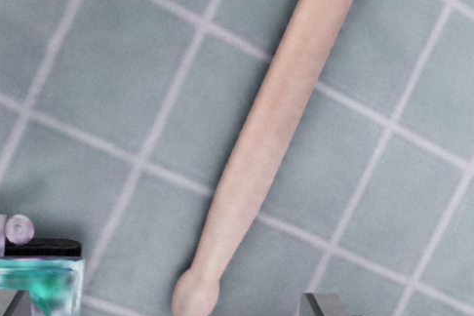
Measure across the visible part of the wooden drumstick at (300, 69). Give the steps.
True size: about 1.5 cm
Edges: (273, 57), (317, 77)
Size in pixels = sqrt((317 - 273)^2 + (77 - 57)^2) = 48 px
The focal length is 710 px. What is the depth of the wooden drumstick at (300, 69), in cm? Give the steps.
Distance from the camera = focal length * true size / size in pixels = 710 * 1.5 / 48 = 22.2 cm
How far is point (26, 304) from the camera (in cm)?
14.8
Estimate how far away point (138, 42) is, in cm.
21.3
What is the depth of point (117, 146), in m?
0.22
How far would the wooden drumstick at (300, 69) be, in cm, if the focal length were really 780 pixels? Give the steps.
Distance from the camera = focal length * true size / size in pixels = 780 * 1.5 / 48 = 24.4 cm
